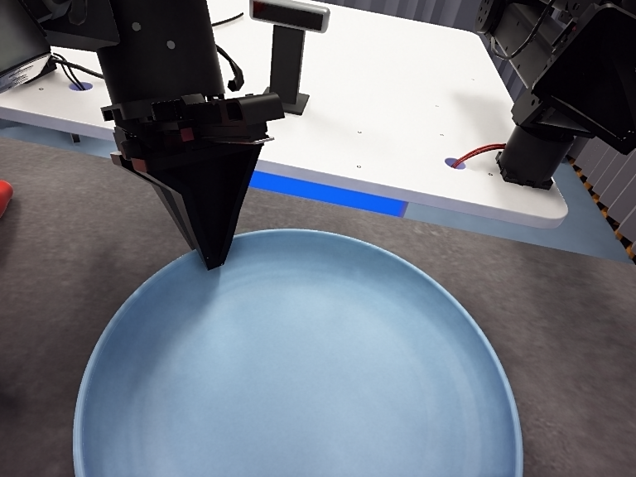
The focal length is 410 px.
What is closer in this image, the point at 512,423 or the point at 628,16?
the point at 512,423

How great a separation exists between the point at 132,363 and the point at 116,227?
0.503 ft

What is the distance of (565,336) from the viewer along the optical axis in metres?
0.302

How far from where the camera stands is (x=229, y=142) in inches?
6.70

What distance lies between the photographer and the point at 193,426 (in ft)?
0.622

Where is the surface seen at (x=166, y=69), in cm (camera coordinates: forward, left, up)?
(18.4, 6.8, 7.7)

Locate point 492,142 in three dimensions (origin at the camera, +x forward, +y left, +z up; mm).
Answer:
(535, -229, 127)

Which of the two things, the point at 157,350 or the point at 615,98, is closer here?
the point at 157,350

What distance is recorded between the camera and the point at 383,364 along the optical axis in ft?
0.749

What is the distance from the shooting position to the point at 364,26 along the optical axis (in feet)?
2.833

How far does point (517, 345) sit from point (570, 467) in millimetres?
80

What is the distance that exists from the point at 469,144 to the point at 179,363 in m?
0.447

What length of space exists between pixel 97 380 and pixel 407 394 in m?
0.151

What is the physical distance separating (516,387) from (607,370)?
0.077 meters

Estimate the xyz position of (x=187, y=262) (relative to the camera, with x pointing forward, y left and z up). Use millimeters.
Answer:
(235, 75, -14)

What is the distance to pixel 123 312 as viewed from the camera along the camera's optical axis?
200 mm

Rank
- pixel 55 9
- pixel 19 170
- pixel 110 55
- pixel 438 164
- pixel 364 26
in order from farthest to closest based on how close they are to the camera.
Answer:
pixel 364 26, pixel 438 164, pixel 19 170, pixel 110 55, pixel 55 9

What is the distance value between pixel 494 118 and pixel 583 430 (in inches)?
18.19

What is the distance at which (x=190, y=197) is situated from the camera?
8.11 inches

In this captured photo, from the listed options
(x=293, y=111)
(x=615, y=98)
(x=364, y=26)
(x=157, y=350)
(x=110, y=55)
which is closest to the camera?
(x=110, y=55)

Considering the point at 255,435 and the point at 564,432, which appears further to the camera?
the point at 564,432

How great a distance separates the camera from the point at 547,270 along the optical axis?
1.170 ft

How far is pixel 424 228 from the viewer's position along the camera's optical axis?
1.231 feet
